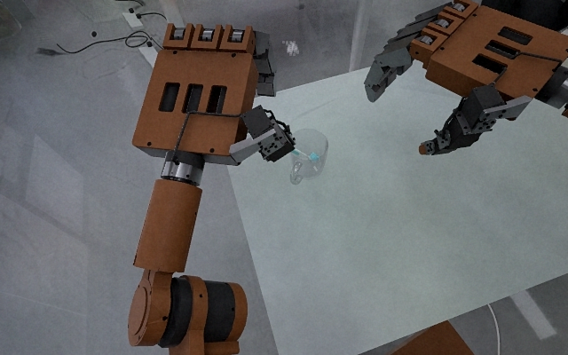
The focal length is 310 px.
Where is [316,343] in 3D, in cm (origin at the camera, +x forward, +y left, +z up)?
(48.9, -5.1, -26.2)

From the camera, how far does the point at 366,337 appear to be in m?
0.490

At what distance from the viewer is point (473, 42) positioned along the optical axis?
39.6cm

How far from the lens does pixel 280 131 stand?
0.355 metres

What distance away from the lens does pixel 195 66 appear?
0.356m

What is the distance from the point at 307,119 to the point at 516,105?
0.459 m

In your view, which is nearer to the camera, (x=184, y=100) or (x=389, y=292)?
(x=184, y=100)

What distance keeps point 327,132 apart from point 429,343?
65.8cm

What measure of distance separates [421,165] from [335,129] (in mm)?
202

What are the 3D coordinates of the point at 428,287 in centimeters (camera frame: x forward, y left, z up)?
(52.5, -24.3, -18.7)

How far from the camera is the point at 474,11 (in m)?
0.417

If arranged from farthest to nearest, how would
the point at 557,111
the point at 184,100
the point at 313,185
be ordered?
the point at 557,111, the point at 313,185, the point at 184,100

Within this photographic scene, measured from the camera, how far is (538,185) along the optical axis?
2.023 feet

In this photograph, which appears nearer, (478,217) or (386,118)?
(478,217)

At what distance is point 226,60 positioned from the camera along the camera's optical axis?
0.352 metres

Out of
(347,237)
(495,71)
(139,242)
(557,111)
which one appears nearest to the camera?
(139,242)

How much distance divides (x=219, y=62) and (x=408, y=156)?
0.476m

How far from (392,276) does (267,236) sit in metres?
0.234

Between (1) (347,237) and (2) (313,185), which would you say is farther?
(2) (313,185)

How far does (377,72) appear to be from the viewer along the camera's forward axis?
49.8 centimetres

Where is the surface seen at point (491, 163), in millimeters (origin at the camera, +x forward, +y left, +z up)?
(650, -433, 29)

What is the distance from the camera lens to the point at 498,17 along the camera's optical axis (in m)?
0.406

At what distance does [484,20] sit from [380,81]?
0.155m
